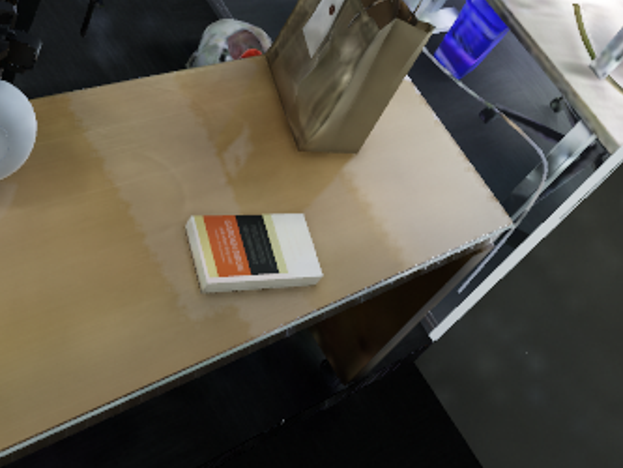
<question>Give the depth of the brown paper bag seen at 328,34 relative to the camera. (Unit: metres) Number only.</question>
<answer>1.87</answer>
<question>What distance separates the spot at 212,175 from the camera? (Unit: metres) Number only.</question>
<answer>1.84</answer>
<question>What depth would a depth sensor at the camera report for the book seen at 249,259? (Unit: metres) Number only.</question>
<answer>1.73</answer>
